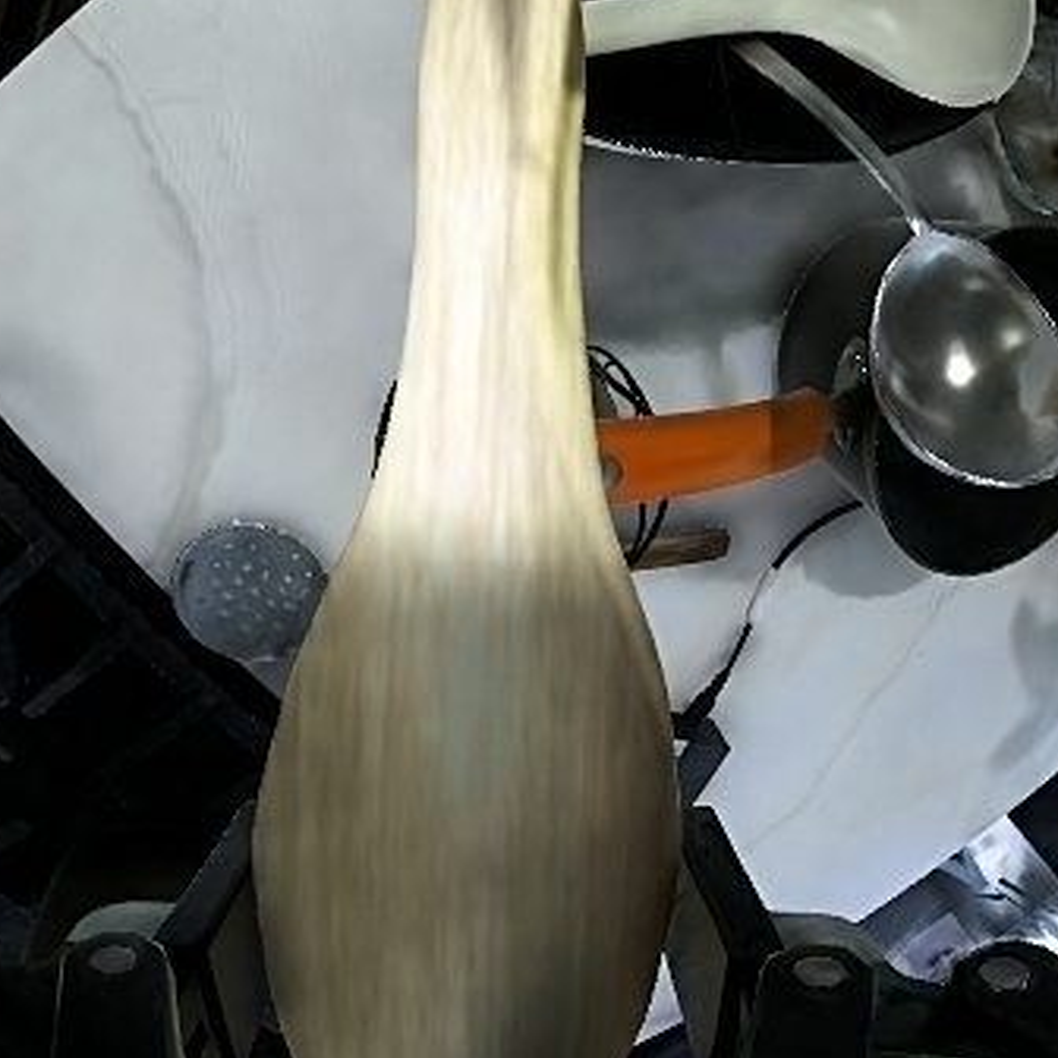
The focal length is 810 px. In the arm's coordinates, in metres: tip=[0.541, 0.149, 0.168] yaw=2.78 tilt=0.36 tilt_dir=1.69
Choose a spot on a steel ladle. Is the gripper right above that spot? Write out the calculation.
Steel ladle: pixel (943, 373)
Going straight down, the gripper lands at: (399, 416)
Gap right in the picture: about 0.152 m
Gap up in the picture: about 0.042 m
Picture right, in the arm's axes = (cos(yaw), sin(yaw)) = (cos(2.78), sin(2.78)) = (-0.935, 0.354)
Picture up, in the arm's axes = (-sin(yaw), cos(yaw)) = (-0.354, -0.935)
Move = gap right * picture right + gap up * picture up = 0.152 * (-0.935, 0.354) + 0.042 * (-0.354, -0.935) = (-0.157, 0.015) m
Target = tip + move = (0.541, 0.149) + (-0.157, 0.015) = (0.384, 0.164) m
Length of the move = sqrt((-0.157)^2 + 0.015^2) = 0.158 m
Lined up (within 0.02 m)? 0.158 >= 0.02, so no
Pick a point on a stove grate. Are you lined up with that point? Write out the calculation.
Stove grate: pixel (152, 647)
Going straight down, the gripper lands at: (399, 416)
Gap right in the picture: about -0.135 m
Gap up in the picture: about -0.138 m
Picture right, in the arm's axes = (cos(yaw), sin(yaw)) = (cos(2.78), sin(2.78)) = (-0.935, 0.354)
Picture up, in the arm's axes = (-sin(yaw), cos(yaw)) = (-0.354, -0.935)
Move = gap right * picture right + gap up * picture up = -0.135 * (-0.935, 0.354) + (-0.138) * (-0.354, -0.935) = (0.175, 0.081) m
Target = tip + move = (0.541, 0.149) + (0.175, 0.081) = (0.716, 0.230) m
Length of the move = sqrt(0.175^2 + 0.081^2) = 0.193 m
Lined up (within 0.02 m)? 0.193 >= 0.02, so no
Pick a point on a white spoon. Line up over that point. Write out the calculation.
White spoon: pixel (946, 36)
Going straight down, the gripper lands at: (399, 416)
Gap right in the picture: about 0.179 m
Gap up in the picture: about 0.149 m
Picture right, in the arm's axes = (cos(yaw), sin(yaw)) = (cos(2.78), sin(2.78)) = (-0.935, 0.354)
Picture up, in the arm's axes = (-sin(yaw), cos(yaw)) = (-0.354, -0.935)
Move = gap right * picture right + gap up * picture up = 0.179 * (-0.935, 0.354) + 0.149 * (-0.354, -0.935) = (-0.220, -0.076) m
Target = tip + move = (0.541, 0.149) + (-0.220, -0.076) = (0.321, 0.073) m
Length of the move = sqrt((-0.220)^2 + (-0.076)^2) = 0.233 m
Lined up already (within 0.02 m)? 0.233 >= 0.02, so no
